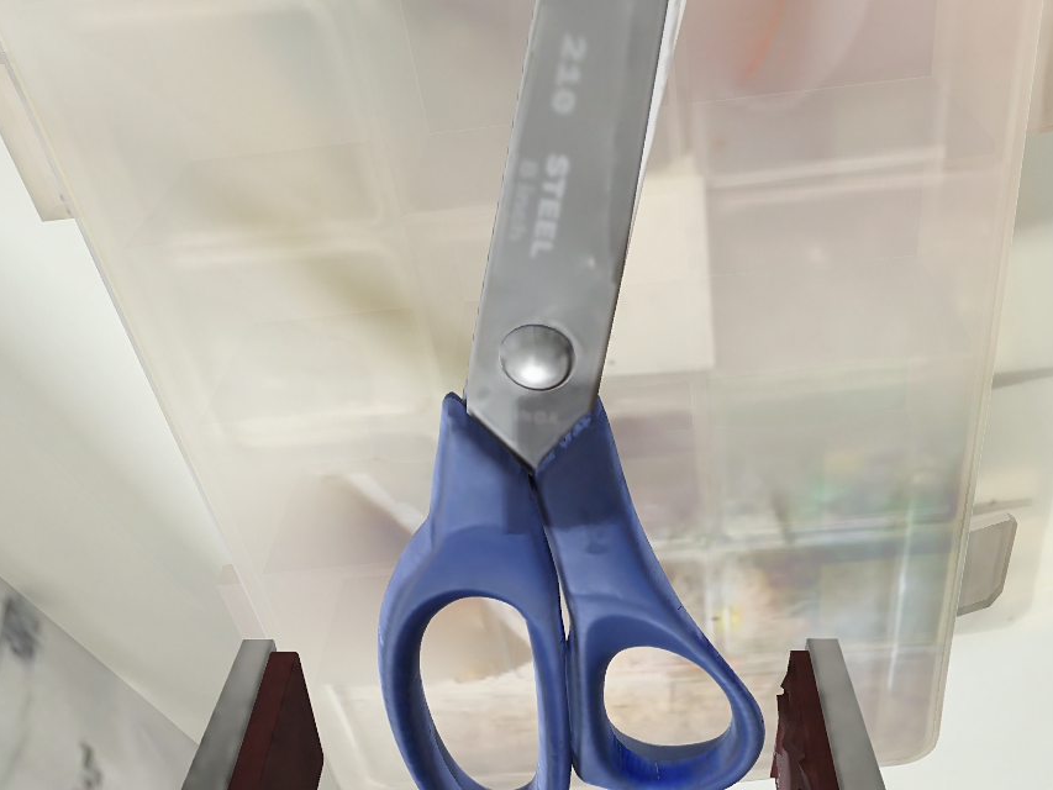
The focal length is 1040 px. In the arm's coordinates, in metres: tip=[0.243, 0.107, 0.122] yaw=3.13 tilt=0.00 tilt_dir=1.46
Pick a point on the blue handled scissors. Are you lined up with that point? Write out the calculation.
Blue handled scissors: at (540, 478)
Spot straight below the gripper: (550, 520)
Gap right in the picture ≈ -0.001 m
Gap up in the picture ≈ 0.007 m
Picture right, in the arm's axes = (cos(yaw), sin(yaw)) = (cos(3.13), sin(3.13)) = (-1.000, 0.012)
Picture up, in the arm's axes = (-sin(yaw), cos(yaw)) = (-0.012, -1.000)
Move = gap right × picture right + gap up × picture up = -0.001 × (-1.000, 0.012) + 0.007 × (-0.012, -1.000) = (0.001, -0.007) m
New position = tip + move = (0.243, 0.107) + (0.001, -0.007) = (0.244, 0.100) m
Length of the move = √(0.001² + (-0.007)²) = 0.007 m
Lined up (within 0.02 m)? 0.007 < 0.02, so yes
